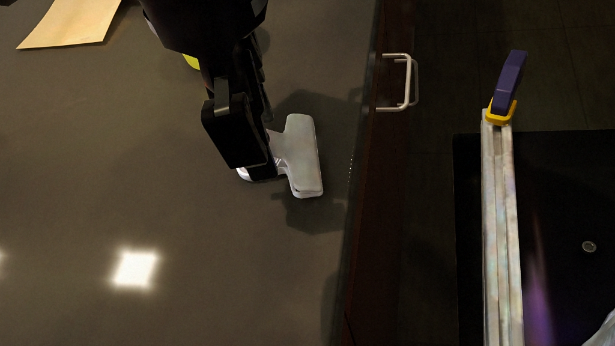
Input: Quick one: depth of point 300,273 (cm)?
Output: 35.5
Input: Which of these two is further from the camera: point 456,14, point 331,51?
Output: point 456,14
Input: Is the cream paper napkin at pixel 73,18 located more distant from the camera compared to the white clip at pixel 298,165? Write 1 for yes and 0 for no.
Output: 1
